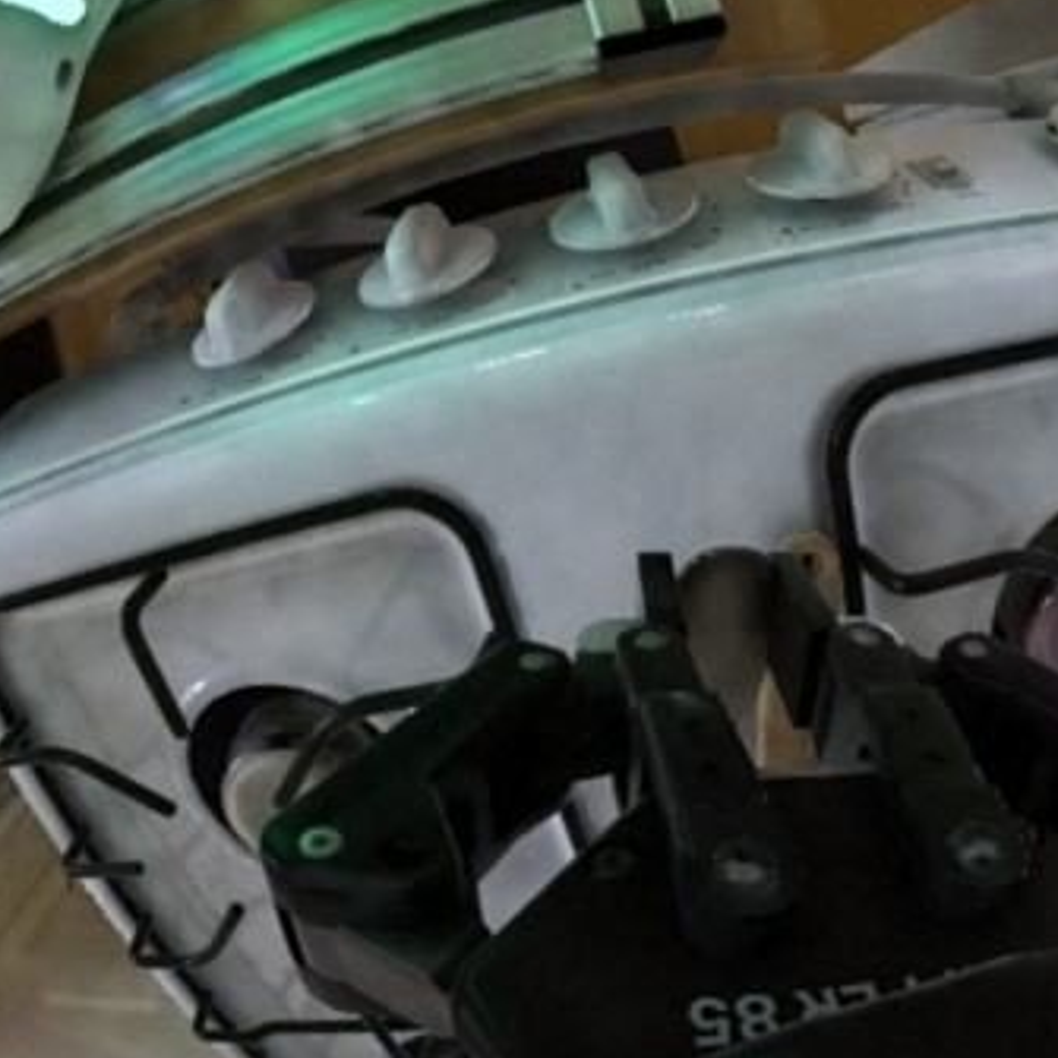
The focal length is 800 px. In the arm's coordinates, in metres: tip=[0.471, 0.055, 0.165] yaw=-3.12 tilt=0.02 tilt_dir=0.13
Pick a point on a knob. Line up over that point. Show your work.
Knob: pixel (592, 222)
Spot straight below the gripper: (682, 496)
Offset right in the picture ≈ -0.027 m
Offset up in the picture ≈ 0.079 m
Picture right, in the arm's axes = (cos(yaw), sin(yaw)) = (cos(-3.12), sin(-3.12)) = (-1.000, -0.022)
Picture up, in the arm's axes = (-sin(yaw), cos(yaw)) = (0.022, -1.000)
Move = offset right × picture right + offset up × picture up = -0.027 × (-1.000, -0.022) + 0.079 × (0.022, -1.000) = (0.029, -0.078) m
New position = tip + move = (0.471, 0.055) + (0.029, -0.078) = (0.500, -0.023) m
Distance to move = √(0.029² + (-0.078)²) = 0.083 m
Lined up before the move (within 0.02 m)? 0.083 ≥ 0.02, so no
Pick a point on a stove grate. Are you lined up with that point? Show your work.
Stove grate: pixel (36, 595)
Spot straight below the gripper: (682, 496)
Offset right in the picture ≈ -0.232 m
Offset up in the picture ≈ -0.039 m
Picture right, in the arm's axes = (cos(yaw), sin(yaw)) = (cos(-3.12), sin(-3.12)) = (-1.000, -0.022)
Picture up, in the arm's axes = (-sin(yaw), cos(yaw)) = (0.022, -1.000)
Move = offset right × picture right + offset up × picture up = -0.232 × (-1.000, -0.022) + (-0.039) × (0.022, -1.000) = (0.231, 0.044) m
New position = tip + move = (0.471, 0.055) + (0.231, 0.044) = (0.702, 0.099) m
Distance to move = √(0.231² + 0.044²) = 0.235 m
Lined up (within 0.02 m)? 0.235 ≥ 0.02, so no
